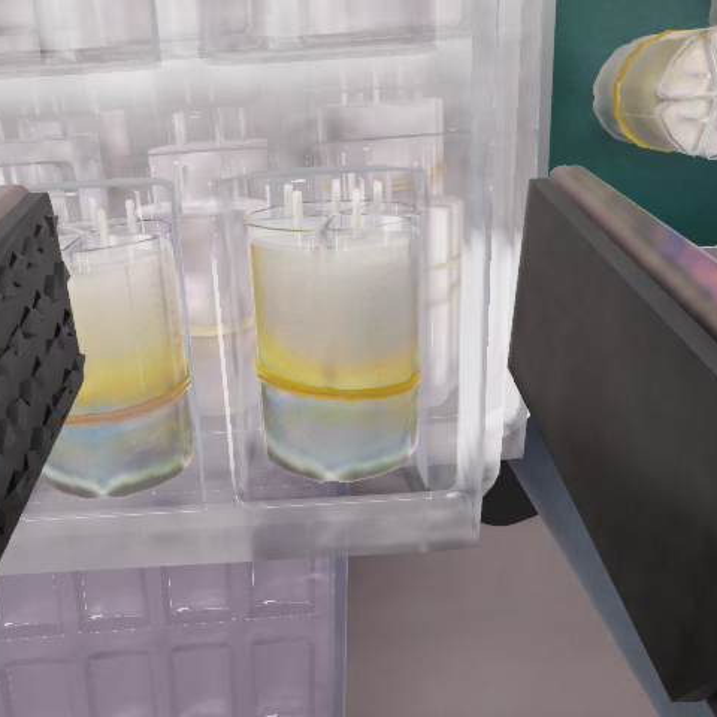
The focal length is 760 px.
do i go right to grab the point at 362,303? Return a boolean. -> True
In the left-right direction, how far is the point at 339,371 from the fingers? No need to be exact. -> Roughly 1 cm right for the point at 339,371.
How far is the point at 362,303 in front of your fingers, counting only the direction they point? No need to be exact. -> The point at 362,303 is 6 cm ahead.
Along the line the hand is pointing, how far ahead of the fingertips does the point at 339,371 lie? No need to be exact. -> It's 6 cm.
